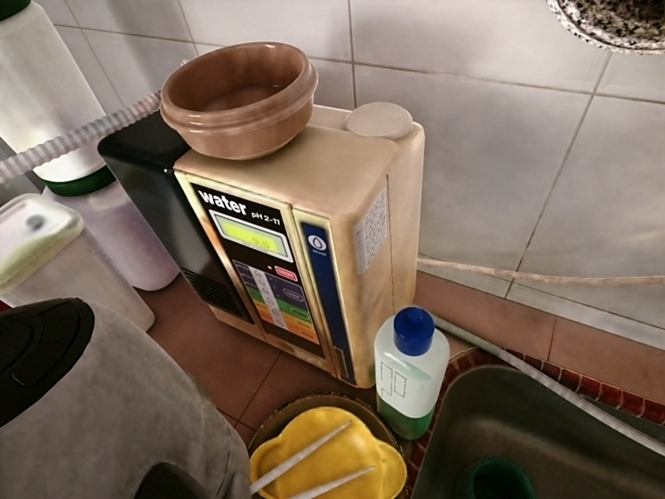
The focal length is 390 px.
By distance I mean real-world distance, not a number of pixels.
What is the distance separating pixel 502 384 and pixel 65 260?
0.53 metres

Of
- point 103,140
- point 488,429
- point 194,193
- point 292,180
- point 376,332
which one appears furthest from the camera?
point 488,429

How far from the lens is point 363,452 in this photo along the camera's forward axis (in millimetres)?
394

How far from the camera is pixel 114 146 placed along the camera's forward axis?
297mm

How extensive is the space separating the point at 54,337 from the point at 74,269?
1.071 feet

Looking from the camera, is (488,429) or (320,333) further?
(488,429)

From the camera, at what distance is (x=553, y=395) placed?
0.47 m

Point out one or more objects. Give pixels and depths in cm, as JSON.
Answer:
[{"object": "white training chopsticks", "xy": [294, 460], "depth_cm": 36.7}, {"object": "green liquid bottle", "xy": [401, 391], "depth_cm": 31.8}, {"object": "brown dish", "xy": [254, 98], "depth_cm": 30.1}]

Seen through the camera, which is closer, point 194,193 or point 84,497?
point 84,497

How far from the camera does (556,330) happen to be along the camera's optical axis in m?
0.48

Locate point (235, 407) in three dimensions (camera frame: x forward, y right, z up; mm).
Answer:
(458, -114, -187)

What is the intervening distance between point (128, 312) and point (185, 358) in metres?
0.09

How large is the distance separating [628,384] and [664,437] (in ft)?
0.22

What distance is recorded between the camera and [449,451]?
533 mm

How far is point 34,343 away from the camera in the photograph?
0.13 metres

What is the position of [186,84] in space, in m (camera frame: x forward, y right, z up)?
(0.272, -0.103, 0.116)

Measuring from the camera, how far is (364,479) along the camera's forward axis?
0.38 metres

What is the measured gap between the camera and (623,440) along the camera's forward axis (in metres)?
0.46
